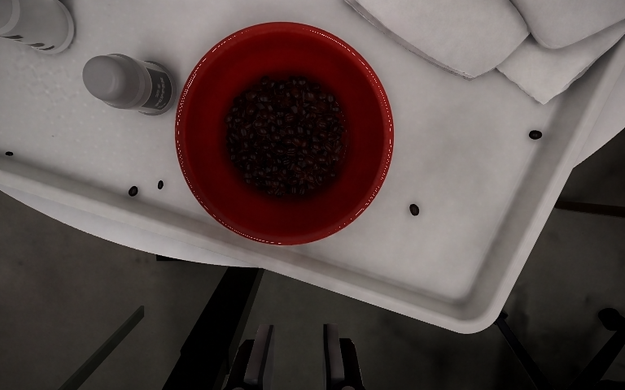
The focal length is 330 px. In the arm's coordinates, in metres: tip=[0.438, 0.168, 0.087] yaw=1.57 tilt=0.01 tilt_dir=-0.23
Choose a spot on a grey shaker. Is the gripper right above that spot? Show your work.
Grey shaker: pixel (100, 73)
Going straight down, the gripper lands at: (306, 231)
Gap right in the image ≈ -0.135 m
Gap up in the image ≈ 0.133 m
Image right, in the arm's axes = (cos(yaw), sin(yaw)) = (cos(1.57), sin(1.57)) = (0.001, 1.000)
Image up, in the arm's axes = (-sin(yaw), cos(yaw)) = (-1.000, 0.001)
Move = gap right × image right + gap up × image up = -0.135 × (0.001, 1.000) + 0.133 × (-1.000, 0.001) = (-0.133, -0.135) m
Goal = tip + move = (0.438, 0.168) + (-0.133, -0.135) = (0.305, 0.033) m
Length of the move = √((-0.133)² + (-0.135)²) = 0.190 m
Lined up (within 0.02 m)? 0.190 ≥ 0.02, so no
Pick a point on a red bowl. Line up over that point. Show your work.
Red bowl: pixel (230, 197)
Going straight down, the gripper lands at: (306, 231)
Gap right in the image ≈ -0.063 m
Gap up in the image ≈ 0.041 m
Image right, in the arm's axes = (cos(yaw), sin(yaw)) = (cos(1.57), sin(1.57)) = (0.001, 1.000)
Image up, in the arm's axes = (-sin(yaw), cos(yaw)) = (-1.000, 0.001)
Move = gap right × image right + gap up × image up = -0.063 × (0.001, 1.000) + 0.041 × (-1.000, 0.001) = (-0.041, -0.063) m
Goal = tip + move = (0.438, 0.168) + (-0.041, -0.063) = (0.397, 0.105) m
Length of the move = √((-0.041)² + (-0.063)²) = 0.075 m
Lined up already (within 0.02 m)? 0.075 ≥ 0.02, so no
